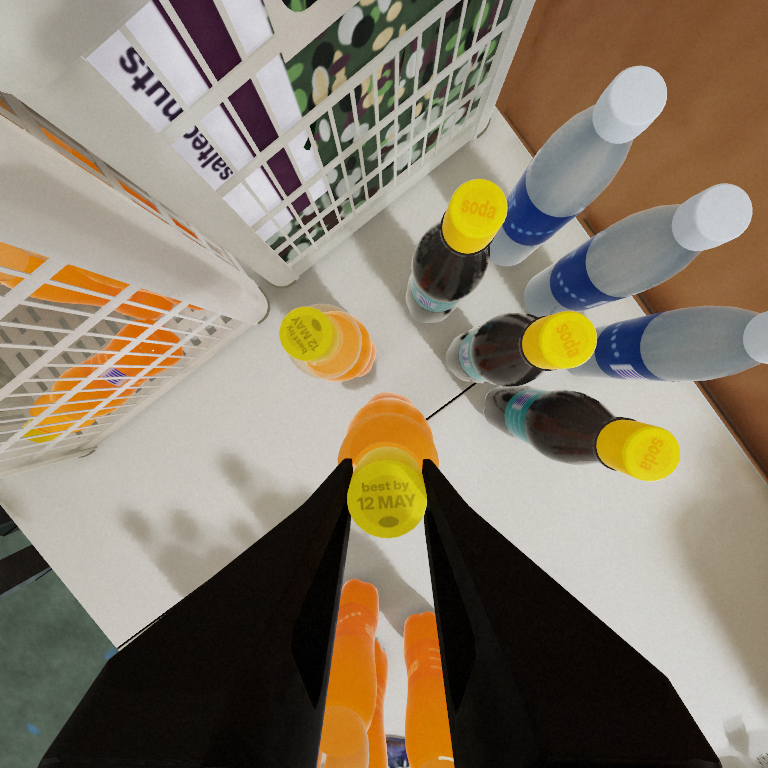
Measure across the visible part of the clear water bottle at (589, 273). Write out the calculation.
True span: about 13.5 cm
Opposite edges: (524, 301), (674, 237)
Span in pixels = sqrt((674 - 524)^2 + (301 - 237)^2) = 163 px
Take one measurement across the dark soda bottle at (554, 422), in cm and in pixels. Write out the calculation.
True span: about 4.9 cm
Opposite edges: (543, 454), (567, 390)
Span in pixels = sqrt((567 - 543)^2 + (454 - 390)^2) = 68 px
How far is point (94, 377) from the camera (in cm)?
22.1
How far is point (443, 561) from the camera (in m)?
0.085
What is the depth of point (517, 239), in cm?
24.3
